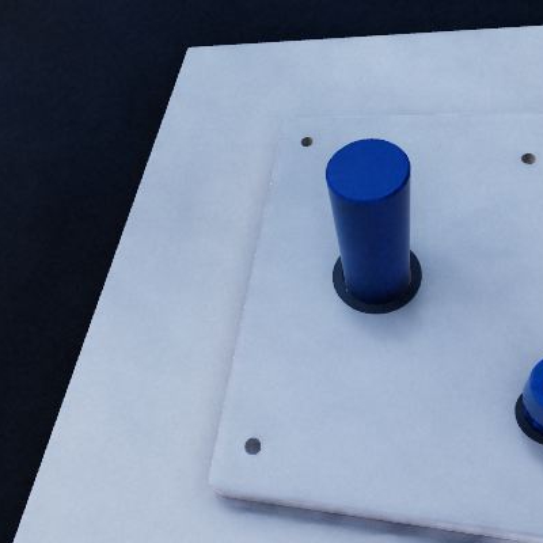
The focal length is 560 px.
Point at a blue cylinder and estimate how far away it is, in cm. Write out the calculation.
Pixel: (380, 266)
Opposite edges: (334, 221), (409, 221)
Size in pixels = 409 - 334 = 75 px
Real size ≈ 1.5 cm
Depth = focal length * real size / size in pixels = 560 * 1.5 / 75 = 11.2 cm
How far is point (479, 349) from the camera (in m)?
0.125
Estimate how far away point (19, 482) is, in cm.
14.7
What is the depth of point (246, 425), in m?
0.127
